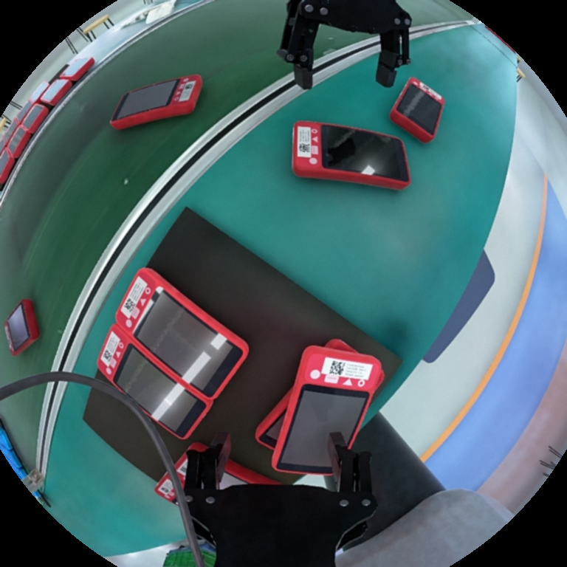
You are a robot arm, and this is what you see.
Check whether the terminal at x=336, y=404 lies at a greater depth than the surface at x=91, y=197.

nope

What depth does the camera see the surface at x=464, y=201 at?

approx. 21.1 cm

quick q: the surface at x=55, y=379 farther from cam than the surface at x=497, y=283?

nope

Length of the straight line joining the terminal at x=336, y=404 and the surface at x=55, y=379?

approx. 16.8 cm

